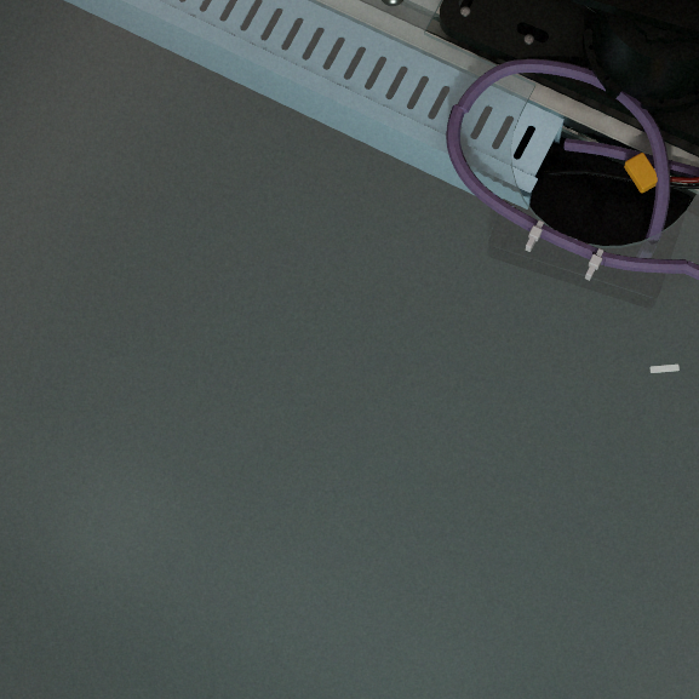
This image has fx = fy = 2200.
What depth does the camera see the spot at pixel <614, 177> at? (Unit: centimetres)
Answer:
102.9
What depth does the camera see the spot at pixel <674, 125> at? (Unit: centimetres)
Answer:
102.2
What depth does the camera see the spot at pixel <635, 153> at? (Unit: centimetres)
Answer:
103.1
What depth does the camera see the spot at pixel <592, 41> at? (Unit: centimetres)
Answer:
102.1
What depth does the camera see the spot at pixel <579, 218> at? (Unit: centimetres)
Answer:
105.6
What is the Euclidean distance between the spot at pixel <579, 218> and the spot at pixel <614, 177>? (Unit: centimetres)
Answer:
3.5
